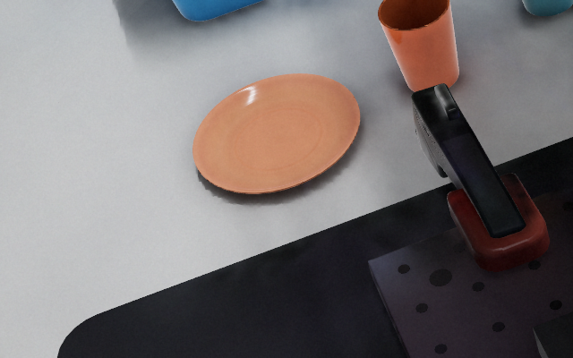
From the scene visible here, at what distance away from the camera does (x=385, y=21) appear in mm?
1104

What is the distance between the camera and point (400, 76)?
44.72 inches

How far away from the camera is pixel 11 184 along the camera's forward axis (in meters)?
1.16

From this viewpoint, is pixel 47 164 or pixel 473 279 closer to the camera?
pixel 473 279

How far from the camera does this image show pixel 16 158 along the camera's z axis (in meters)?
1.17

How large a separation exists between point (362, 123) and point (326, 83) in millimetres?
37

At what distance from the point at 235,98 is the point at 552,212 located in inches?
13.44

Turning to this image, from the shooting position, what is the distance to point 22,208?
1139 millimetres

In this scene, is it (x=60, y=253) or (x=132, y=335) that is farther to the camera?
(x=60, y=253)

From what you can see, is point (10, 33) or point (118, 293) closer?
point (118, 293)

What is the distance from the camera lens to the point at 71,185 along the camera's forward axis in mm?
1142

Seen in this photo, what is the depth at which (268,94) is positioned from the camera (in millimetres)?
1147

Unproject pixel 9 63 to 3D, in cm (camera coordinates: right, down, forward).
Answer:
(-17.6, -7.3, 124.5)

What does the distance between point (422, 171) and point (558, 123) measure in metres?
0.08

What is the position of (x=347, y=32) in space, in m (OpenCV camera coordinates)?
(0.037, -0.088, 1.178)

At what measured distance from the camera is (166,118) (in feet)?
3.82

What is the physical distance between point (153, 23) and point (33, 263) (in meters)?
0.21
